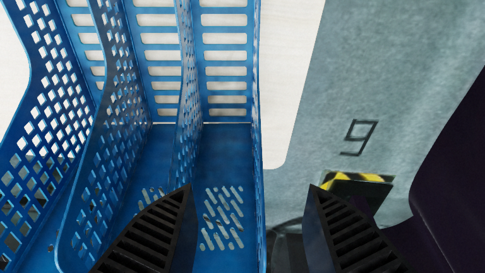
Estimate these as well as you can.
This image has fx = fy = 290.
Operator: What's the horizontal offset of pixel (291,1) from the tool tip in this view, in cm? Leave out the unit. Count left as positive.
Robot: -5.9
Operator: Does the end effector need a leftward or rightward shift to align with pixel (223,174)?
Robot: left
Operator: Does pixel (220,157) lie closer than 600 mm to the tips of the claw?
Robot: Yes
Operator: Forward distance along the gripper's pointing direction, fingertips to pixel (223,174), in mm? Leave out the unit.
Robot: 208
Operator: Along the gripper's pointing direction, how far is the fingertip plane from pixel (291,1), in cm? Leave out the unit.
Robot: 32.5
